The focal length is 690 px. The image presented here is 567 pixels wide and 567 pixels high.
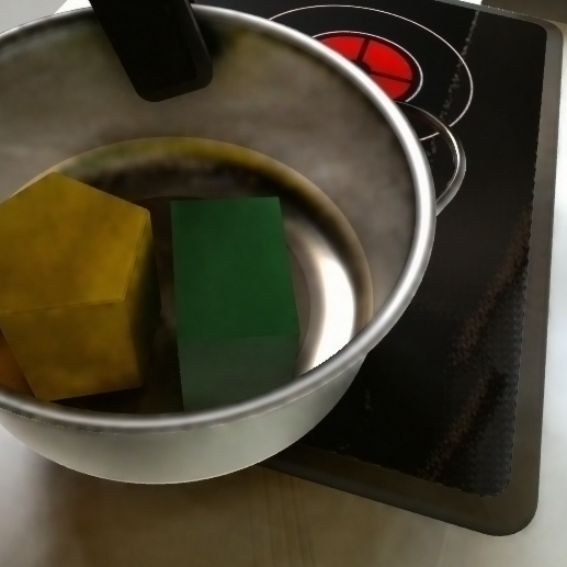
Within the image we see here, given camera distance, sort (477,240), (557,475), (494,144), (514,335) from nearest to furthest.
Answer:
(557,475) < (514,335) < (477,240) < (494,144)

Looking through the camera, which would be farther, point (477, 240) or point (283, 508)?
point (477, 240)

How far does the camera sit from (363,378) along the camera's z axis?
21.3 cm

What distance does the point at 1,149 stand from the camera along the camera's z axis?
188mm

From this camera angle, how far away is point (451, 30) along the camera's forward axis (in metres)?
0.344

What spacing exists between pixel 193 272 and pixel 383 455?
0.272 feet

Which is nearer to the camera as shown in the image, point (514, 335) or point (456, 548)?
point (456, 548)

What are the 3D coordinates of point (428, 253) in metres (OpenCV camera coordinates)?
(0.030, -0.006, 0.144)

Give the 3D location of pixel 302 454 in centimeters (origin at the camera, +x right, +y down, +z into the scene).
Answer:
(0.5, 4.9, 19.5)

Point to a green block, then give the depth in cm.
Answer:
(239, 274), 15.5 cm

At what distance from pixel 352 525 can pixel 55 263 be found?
0.105 meters

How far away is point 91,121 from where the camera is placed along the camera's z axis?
0.670 feet

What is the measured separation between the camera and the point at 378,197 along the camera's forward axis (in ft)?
0.598

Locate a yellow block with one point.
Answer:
[98, 309]

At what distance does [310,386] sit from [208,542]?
0.261 ft

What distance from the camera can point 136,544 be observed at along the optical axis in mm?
180

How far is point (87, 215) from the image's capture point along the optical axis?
0.507 feet

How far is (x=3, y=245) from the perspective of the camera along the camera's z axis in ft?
0.486
